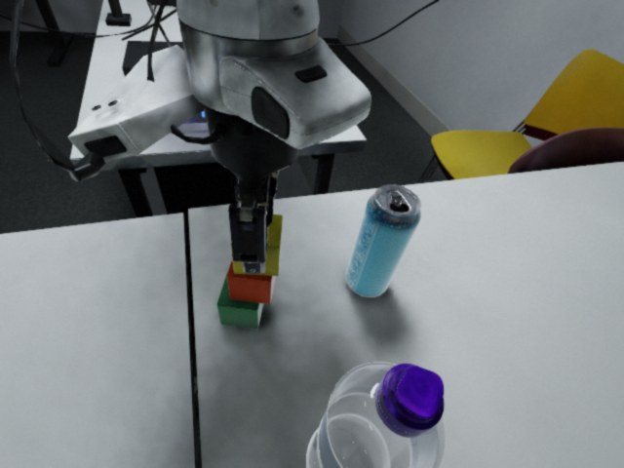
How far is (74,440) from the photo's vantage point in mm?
330

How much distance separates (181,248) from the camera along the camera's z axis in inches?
19.98

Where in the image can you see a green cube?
(235, 312)

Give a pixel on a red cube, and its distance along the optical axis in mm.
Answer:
(250,285), 373 mm

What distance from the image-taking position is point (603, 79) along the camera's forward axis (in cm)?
113.0

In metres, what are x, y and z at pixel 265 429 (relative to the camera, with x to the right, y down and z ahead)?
(-0.050, 0.211, 0.354)

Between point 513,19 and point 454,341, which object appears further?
point 513,19

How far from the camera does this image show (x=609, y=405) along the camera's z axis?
41.1 centimetres

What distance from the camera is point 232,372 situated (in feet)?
1.279

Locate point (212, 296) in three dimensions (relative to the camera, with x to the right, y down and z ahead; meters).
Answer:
(-0.139, 0.087, 0.456)

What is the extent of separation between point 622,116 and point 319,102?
4.513 feet

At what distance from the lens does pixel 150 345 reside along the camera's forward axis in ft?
1.317

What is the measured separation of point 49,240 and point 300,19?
0.509 meters

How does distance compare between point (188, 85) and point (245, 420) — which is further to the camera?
point (245, 420)

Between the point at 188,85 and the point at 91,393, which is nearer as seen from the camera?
the point at 188,85

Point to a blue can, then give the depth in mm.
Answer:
[370, 272], 433 mm

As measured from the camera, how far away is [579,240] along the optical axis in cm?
61.9

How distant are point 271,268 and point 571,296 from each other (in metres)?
0.492

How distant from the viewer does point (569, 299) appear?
51.9 cm

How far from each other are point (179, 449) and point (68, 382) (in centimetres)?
14.9
